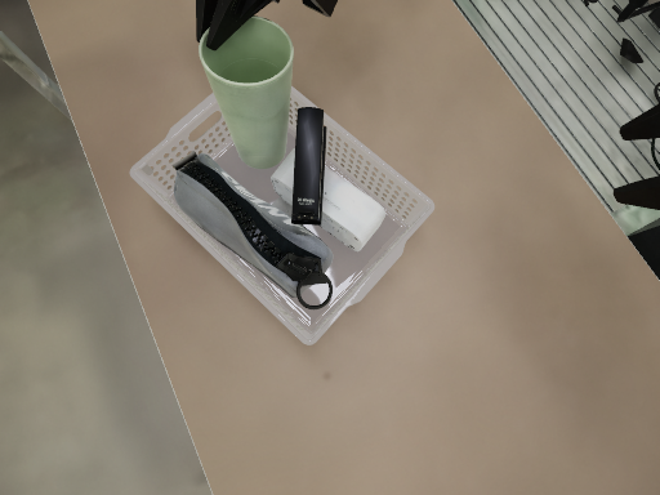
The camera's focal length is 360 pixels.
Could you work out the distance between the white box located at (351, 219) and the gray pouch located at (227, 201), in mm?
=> 134
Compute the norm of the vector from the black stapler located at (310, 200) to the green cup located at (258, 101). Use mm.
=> 106
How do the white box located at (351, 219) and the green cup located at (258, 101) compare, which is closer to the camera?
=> green cup
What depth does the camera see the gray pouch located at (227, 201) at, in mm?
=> 379
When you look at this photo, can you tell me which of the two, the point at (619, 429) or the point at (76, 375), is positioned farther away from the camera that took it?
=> point at (76, 375)
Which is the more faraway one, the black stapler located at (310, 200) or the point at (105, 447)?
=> point at (105, 447)
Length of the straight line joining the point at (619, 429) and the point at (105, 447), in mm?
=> 1409
